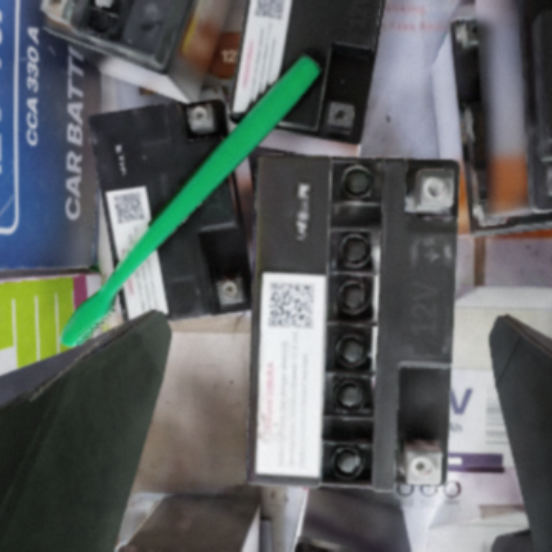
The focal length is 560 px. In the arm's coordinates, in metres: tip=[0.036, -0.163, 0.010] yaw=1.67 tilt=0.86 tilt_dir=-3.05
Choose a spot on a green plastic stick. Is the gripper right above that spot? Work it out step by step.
Green plastic stick: pixel (189, 192)
Where the gripper would land: (330, 294)
Error right in the picture ≈ -0.073 m
Error up in the picture ≈ 0.044 m
Picture right, in the arm's axes = (cos(yaw), sin(yaw)) = (cos(1.67), sin(1.67)) = (-0.099, 0.995)
Picture up, in the arm's axes = (-sin(yaw), cos(yaw)) = (-0.995, -0.099)
Move = error right × picture right + error up × picture up = -0.073 × (-0.099, 0.995) + 0.044 × (-0.995, -0.099) = (-0.037, -0.077) m
New position = tip + move = (0.036, -0.163) + (-0.037, -0.077) = (-0.001, -0.240) m
Distance to move = √((-0.037)² + (-0.077)²) = 0.085 m
Lined up (within 0.02 m)? 0.085 ≥ 0.02, so no
